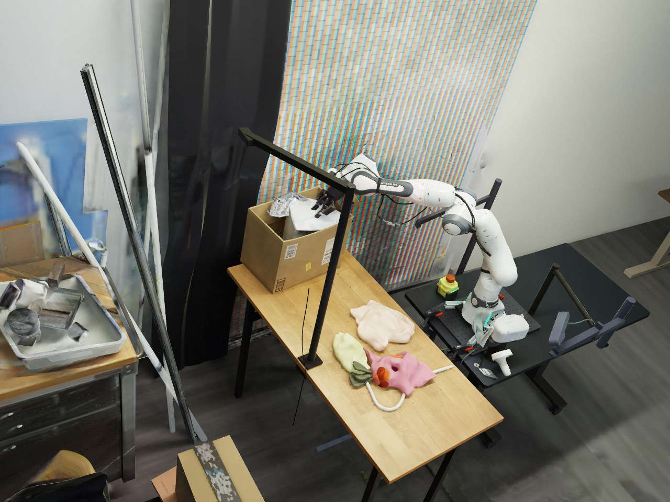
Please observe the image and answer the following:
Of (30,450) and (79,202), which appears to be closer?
(30,450)

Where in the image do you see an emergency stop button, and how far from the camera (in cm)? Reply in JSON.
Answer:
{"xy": [449, 284], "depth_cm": 322.7}

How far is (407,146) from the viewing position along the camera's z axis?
3593 millimetres

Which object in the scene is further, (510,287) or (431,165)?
(431,165)

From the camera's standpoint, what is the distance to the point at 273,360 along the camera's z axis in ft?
12.60

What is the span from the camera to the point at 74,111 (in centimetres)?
257.2

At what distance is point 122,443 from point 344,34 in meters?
1.96

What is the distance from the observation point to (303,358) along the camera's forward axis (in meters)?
2.64

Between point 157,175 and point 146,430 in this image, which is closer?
point 157,175

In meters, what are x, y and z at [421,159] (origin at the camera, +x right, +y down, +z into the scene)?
(0.477, -0.506, 3.720)

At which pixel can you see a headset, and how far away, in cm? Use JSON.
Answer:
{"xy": [518, 330], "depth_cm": 287.0}

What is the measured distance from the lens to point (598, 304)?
11.388 feet

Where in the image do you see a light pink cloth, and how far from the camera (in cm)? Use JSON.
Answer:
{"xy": [386, 323], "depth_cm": 287.9}

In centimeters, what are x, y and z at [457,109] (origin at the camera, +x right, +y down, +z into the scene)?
(65.8, -75.8, 361.7)

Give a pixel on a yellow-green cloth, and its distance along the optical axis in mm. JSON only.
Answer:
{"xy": [353, 353], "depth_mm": 2742}

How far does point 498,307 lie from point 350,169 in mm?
932

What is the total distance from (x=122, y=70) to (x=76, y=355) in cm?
107.6

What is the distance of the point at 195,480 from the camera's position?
2317mm

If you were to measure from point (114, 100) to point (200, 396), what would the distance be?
165.1 centimetres

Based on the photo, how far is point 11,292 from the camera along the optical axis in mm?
2378

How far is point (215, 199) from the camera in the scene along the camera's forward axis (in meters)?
3.02
